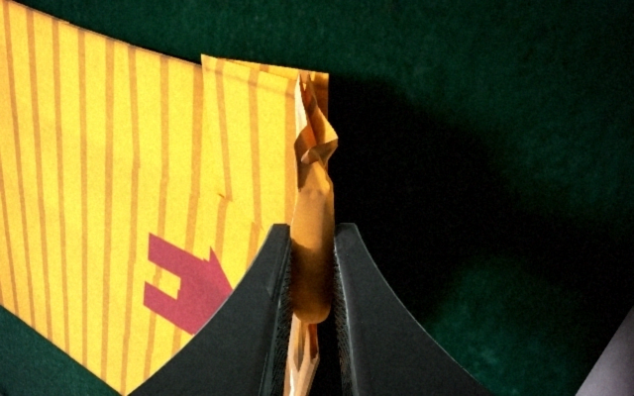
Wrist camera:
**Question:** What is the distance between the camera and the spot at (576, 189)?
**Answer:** Maybe 16.4 cm.

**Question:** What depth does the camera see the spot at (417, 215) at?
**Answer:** Maybe 19.6 cm.

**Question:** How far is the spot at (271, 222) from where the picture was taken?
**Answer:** Close to 21.3 cm.

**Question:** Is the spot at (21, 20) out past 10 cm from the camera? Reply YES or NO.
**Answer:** YES.

